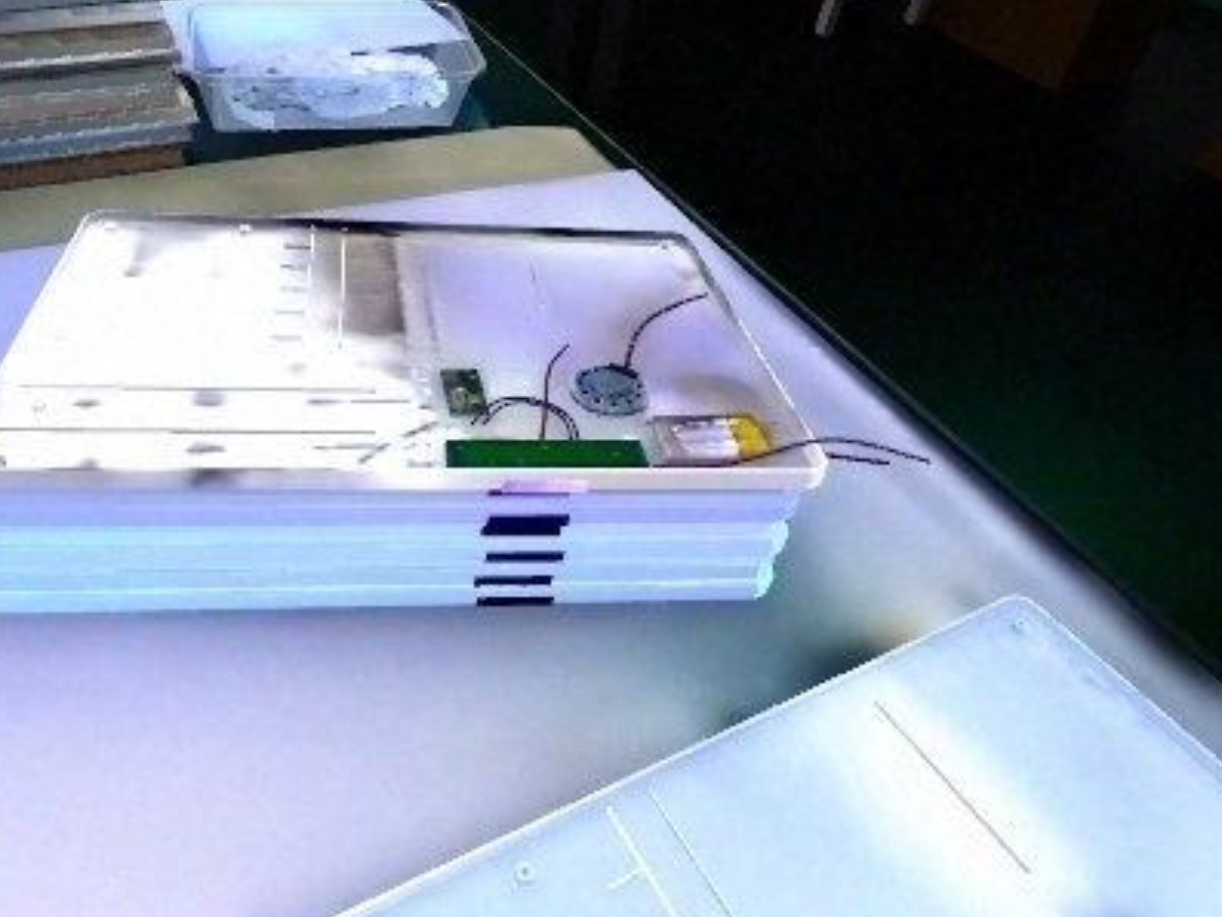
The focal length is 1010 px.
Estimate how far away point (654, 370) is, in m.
0.392
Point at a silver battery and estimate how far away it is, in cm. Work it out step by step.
Pixel: (669, 429)
Endpoints: (652, 436), (762, 436)
Apparent size = 762 - 652 = 110 px
Physical size ≈ 4.0 cm
Depth = focal length * physical size / apparent size = 1010 * 4.0 / 110 = 36.7 cm
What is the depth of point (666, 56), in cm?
106.4
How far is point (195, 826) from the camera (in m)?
0.290
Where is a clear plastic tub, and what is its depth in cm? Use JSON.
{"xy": [337, 100], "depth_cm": 62.6}
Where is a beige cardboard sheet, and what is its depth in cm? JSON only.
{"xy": [41, 216], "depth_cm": 52.8}
